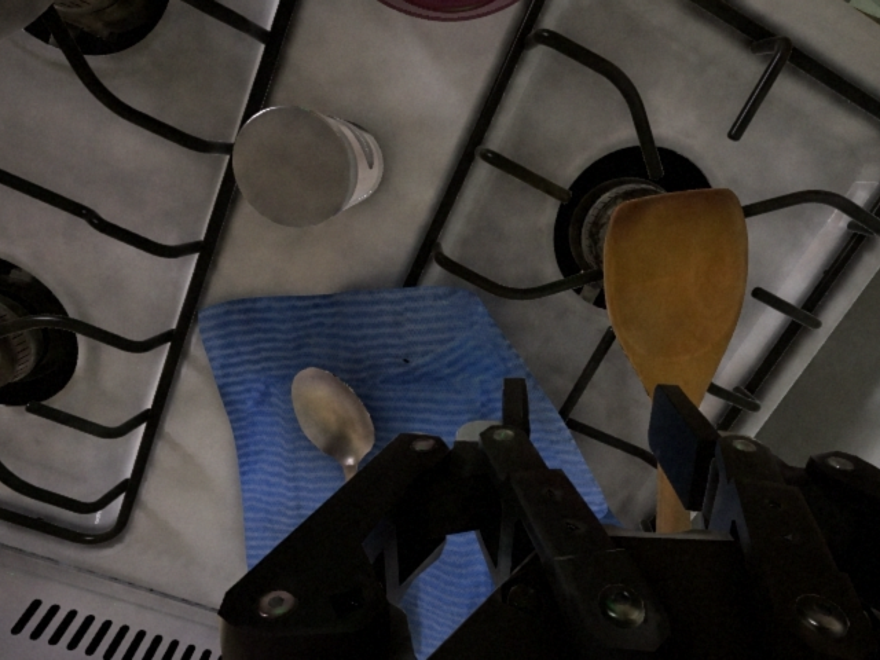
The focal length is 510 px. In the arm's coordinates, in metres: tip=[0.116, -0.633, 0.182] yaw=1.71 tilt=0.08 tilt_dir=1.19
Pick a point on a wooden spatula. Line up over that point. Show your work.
Wooden spatula: pixel (696, 275)
Where the gripper would land: (525, 282)
Error right in the picture ≈ 0.079 m
Error up in the picture ≈ 0.021 m
Picture right, in the arm's axes = (cos(yaw), sin(yaw)) = (cos(1.71), sin(1.71)) = (-0.139, 0.990)
Picture up, in the arm's axes = (-sin(yaw), cos(yaw)) = (-0.990, -0.139)
Move = error right × picture right + error up × picture up = 0.079 × (-0.139, 0.990) + 0.021 × (-0.990, -0.139) = (-0.032, 0.075) m
Goal = tip + move = (0.116, -0.633) + (-0.032, 0.075) = (0.084, -0.558) m
Length of the move = √((-0.032)² + 0.075²) = 0.082 m
Already lined up (within 0.02 m)? 0.082 ≥ 0.02, so no
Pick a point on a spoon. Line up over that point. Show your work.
Spoon: pixel (344, 415)
Where the gripper would land: (525, 282)
Error right in the picture ≈ -0.103 m
Error up in the picture ≈ -0.061 m
Picture right, in the arm's axes = (cos(yaw), sin(yaw)) = (cos(1.71), sin(1.71)) = (-0.139, 0.990)
Picture up, in the arm's axes = (-sin(yaw), cos(yaw)) = (-0.990, -0.139)
Move = error right × picture right + error up × picture up = -0.103 × (-0.139, 0.990) + (-0.061) × (-0.990, -0.139) = (0.075, -0.093) m
Goal = tip + move = (0.116, -0.633) + (0.075, -0.093) = (0.191, -0.726) m
Length of the move = √(0.075² + (-0.093)²) = 0.119 m
Already lined up (within 0.02 m)? 0.119 ≥ 0.02, so no
